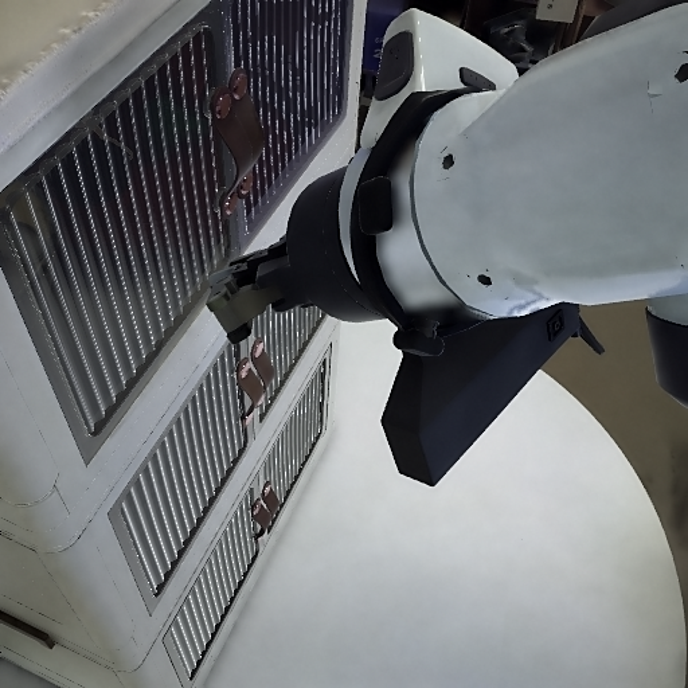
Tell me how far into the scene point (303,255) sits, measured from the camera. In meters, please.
0.349
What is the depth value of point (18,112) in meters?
0.298
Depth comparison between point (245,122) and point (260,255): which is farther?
point (245,122)
